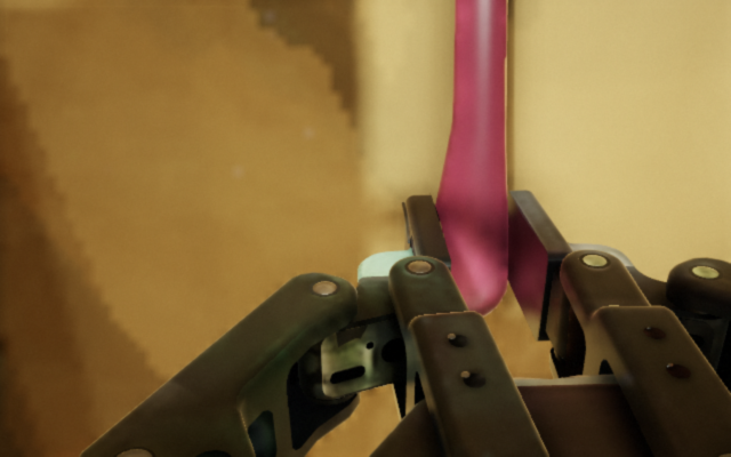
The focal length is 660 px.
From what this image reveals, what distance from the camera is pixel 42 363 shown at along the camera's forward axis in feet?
0.738

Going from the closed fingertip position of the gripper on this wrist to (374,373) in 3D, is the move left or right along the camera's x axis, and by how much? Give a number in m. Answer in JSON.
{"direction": "left", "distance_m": 0.024}

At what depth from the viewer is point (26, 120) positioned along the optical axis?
18.6cm

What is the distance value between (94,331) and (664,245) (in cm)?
17.7

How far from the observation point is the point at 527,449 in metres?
0.078

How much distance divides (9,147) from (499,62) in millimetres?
140

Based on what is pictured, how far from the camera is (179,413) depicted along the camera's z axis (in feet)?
0.299

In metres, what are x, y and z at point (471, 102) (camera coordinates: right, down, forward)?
(0.024, -0.029, 0.151)

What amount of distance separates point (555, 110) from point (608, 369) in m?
0.083

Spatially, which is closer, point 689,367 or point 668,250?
point 689,367

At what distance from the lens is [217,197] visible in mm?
190

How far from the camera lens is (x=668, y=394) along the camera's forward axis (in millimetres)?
86

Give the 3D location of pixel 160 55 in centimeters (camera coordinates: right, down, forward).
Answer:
(-5.4, -4.6, 17.4)

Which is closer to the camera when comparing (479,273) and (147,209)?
(479,273)

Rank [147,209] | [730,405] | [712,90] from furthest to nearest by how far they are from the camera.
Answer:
[147,209] > [712,90] > [730,405]

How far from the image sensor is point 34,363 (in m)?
0.225

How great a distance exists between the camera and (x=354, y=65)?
169 mm

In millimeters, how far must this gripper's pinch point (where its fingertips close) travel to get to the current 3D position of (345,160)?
38

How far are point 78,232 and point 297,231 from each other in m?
0.068

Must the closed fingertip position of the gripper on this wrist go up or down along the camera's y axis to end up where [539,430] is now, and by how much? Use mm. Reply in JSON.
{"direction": "down", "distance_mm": 28}

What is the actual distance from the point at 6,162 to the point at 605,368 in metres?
0.173

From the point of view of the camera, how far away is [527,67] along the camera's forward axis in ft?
0.541

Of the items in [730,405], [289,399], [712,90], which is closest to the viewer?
[730,405]

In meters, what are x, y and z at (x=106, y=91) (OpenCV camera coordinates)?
(-0.070, -0.037, 0.180)

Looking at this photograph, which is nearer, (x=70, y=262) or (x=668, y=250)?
(x=668, y=250)

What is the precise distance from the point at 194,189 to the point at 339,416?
0.092 meters

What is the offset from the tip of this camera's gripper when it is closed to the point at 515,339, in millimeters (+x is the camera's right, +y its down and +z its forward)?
(19, 34, 28)
